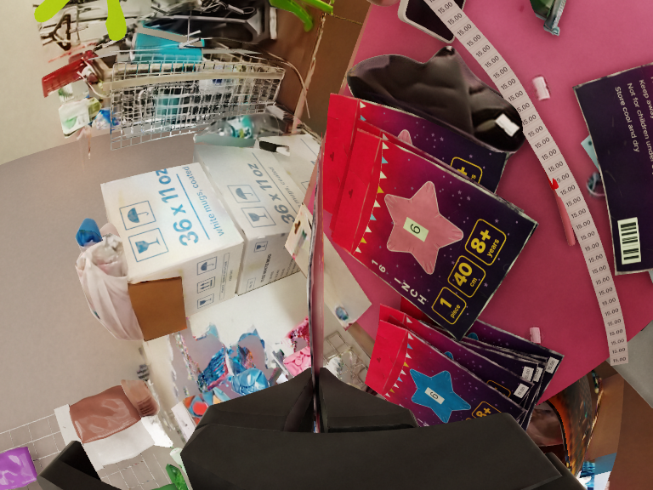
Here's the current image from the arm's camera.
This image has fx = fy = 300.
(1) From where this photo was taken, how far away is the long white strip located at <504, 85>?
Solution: About 8.2 inches.
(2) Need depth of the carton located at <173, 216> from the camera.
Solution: 26.8 inches or so.
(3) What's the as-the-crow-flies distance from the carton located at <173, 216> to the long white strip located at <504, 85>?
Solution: That's roughly 28.5 inches.
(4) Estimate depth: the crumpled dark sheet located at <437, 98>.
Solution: About 10.0 inches from the camera.
